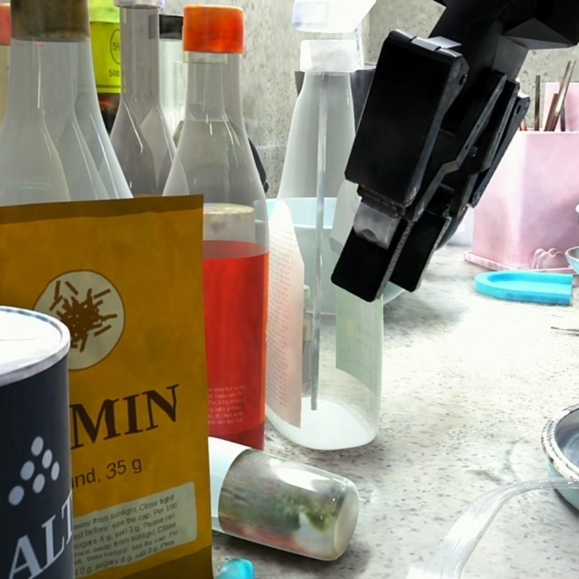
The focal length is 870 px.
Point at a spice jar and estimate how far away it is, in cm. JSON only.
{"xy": [327, 511], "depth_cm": 38.1}
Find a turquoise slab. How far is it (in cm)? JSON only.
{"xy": [522, 290], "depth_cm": 91.0}
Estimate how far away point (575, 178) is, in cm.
105.5
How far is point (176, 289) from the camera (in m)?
0.34
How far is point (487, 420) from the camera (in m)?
0.57
